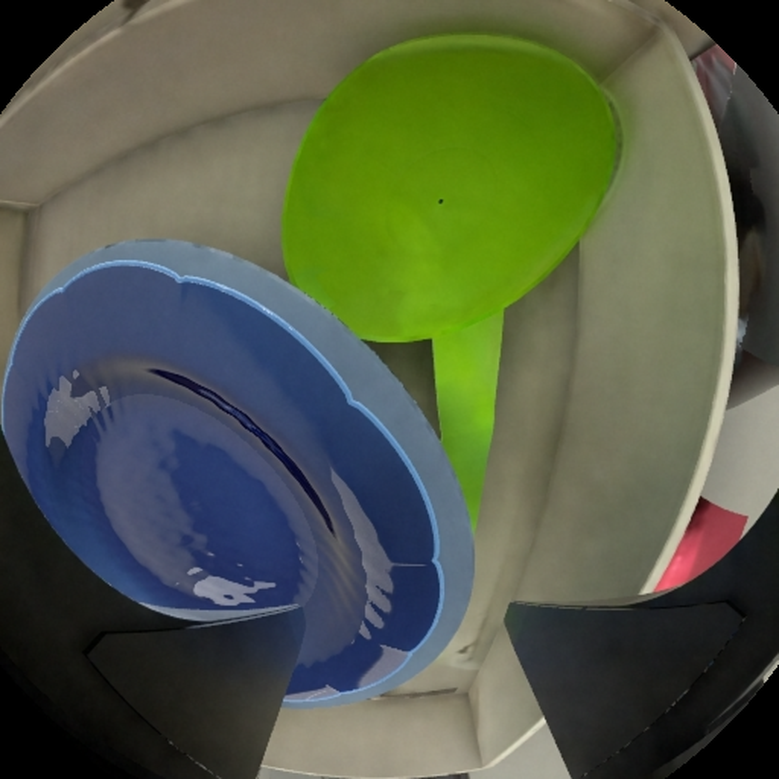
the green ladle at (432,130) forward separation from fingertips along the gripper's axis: 0.026 metres
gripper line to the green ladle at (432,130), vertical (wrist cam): up by 0.172 metres
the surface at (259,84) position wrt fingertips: left by 0.057 metres, up by 0.200 metres, forward by 0.021 metres
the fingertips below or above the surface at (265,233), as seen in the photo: below
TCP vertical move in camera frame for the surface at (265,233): up
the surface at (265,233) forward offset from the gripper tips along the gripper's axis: 0.042 metres
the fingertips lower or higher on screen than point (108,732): higher
